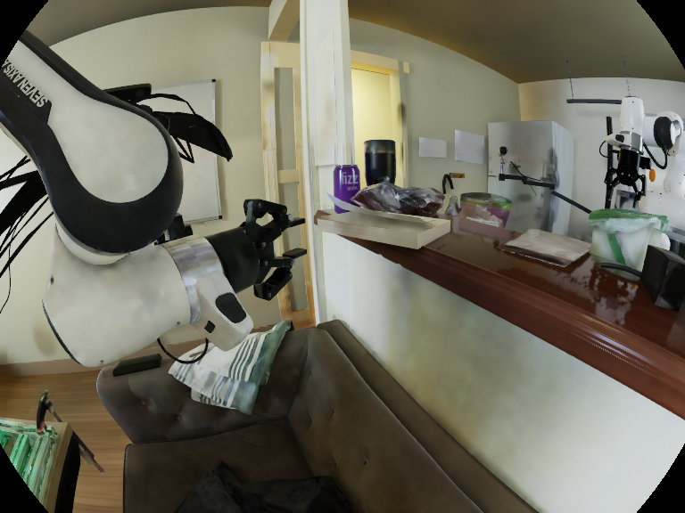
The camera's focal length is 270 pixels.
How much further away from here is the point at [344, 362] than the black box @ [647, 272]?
44.5cm
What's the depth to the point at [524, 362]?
28.5cm
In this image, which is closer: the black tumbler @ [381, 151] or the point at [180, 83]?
The black tumbler @ [381, 151]
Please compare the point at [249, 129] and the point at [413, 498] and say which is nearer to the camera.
The point at [413, 498]
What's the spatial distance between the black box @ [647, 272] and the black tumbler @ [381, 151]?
61.5cm
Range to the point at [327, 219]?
47.1cm
